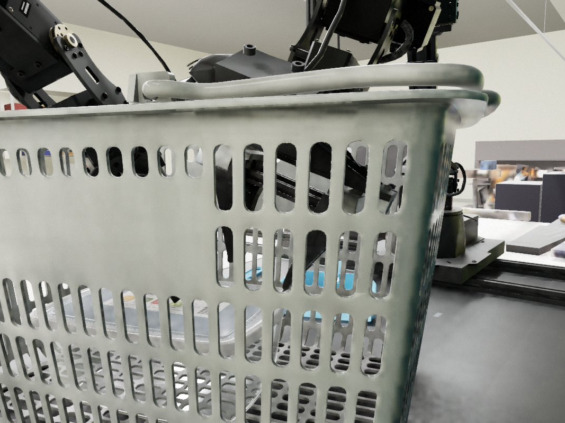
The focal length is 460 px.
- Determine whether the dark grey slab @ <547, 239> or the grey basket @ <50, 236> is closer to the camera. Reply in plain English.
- The grey basket is closer to the camera.
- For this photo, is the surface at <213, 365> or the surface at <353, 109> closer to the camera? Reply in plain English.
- Should be the surface at <353, 109>.
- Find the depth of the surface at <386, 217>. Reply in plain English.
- Depth: 8.2 inches.
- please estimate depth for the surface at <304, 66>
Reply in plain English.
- The camera is 9.1 inches from the surface at <304, 66>.
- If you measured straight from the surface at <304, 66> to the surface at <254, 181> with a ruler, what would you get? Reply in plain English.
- About 5.1 inches apart.
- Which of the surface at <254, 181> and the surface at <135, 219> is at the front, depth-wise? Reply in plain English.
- the surface at <135, 219>
